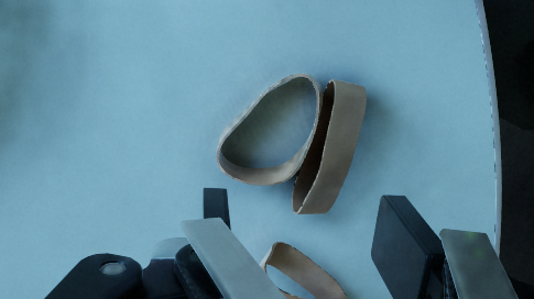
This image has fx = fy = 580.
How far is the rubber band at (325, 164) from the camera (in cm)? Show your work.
Physical span ≈ 5.4 cm
Endpoints: (309, 214), (352, 83)
Apparent span = √((352 − 309)² + (214 − 83)²) = 138 px
Distance = focal length × physical span ÷ apparent span = 580 × 5.4 ÷ 138 = 22.7 cm
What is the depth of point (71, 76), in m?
0.223
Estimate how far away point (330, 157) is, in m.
0.218
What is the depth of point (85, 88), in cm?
22.5
